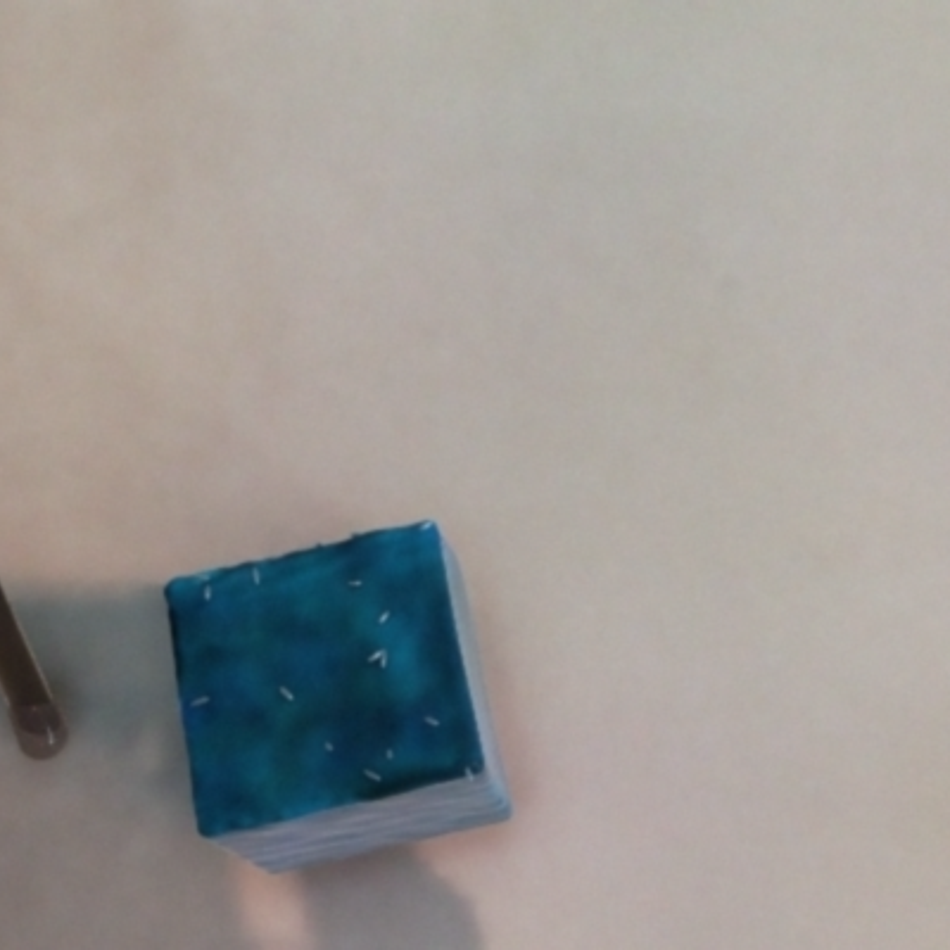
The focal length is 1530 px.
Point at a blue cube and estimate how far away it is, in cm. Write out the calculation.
Location: (347, 656)
Endpoints: (183, 730), (482, 668)
Size in the image = √((482 - 183)² + (730 - 668)²) = 305 px
Actual size ≈ 6.5 cm
Depth = focal length × actual size / size in the image = 1530 × 6.5 / 305 = 32.6 cm
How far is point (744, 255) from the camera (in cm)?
41.8
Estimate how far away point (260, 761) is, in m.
0.308
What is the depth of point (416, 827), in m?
0.345
